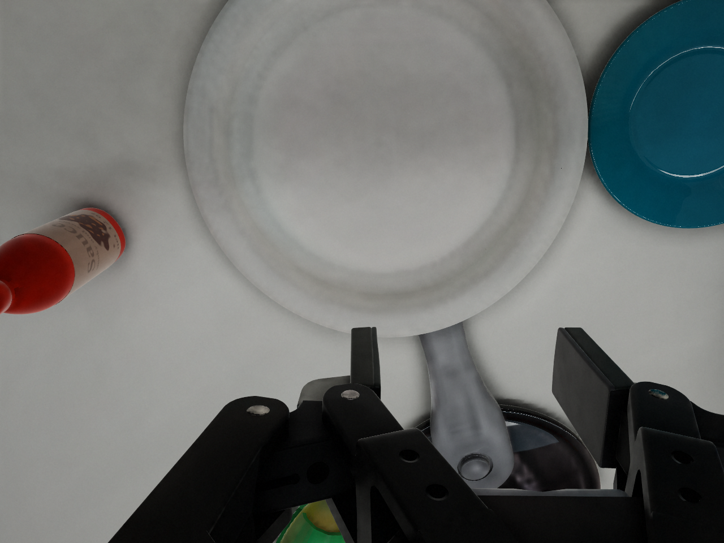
Estimate the distance that separates the surface at (289,307) and the red sauce bottle at (55,275). Give it in inches. Just the number. 4.0
In this image, which is closer: the surface at (543,202) or the surface at (650,397)? surface at (650,397)
If I'm looking through this camera, how far away is the surface at (626,91)? Give it in inches. Just the number. 9.9
For this image, determine the depth of the red sauce bottle at (55,275). Give it in inches. Just the number. 9.0
Estimate how far from the lens the surface at (289,307) is. Give it in inches. Just the number. 11.0
